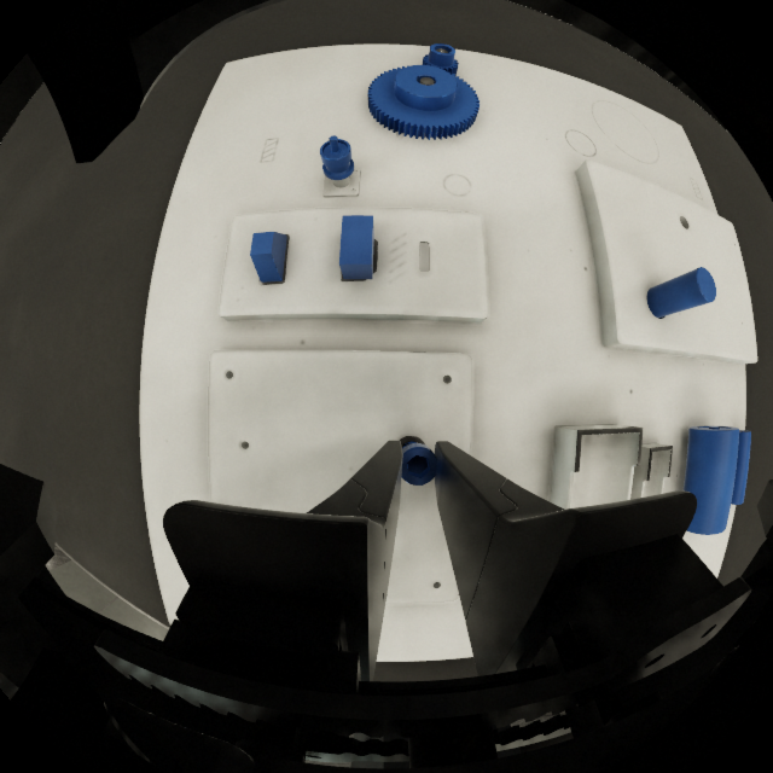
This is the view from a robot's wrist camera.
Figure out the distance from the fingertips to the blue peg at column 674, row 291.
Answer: About 13.8 cm from the blue peg at column 674, row 291.
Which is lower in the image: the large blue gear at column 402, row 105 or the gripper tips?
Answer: In the image, the gripper tips appear lower than the large blue gear at column 402, row 105.
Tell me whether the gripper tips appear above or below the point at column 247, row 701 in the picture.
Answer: In the picture, the gripper tips are above the point at column 247, row 701.
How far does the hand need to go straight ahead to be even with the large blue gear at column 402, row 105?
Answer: 7.8 cm.
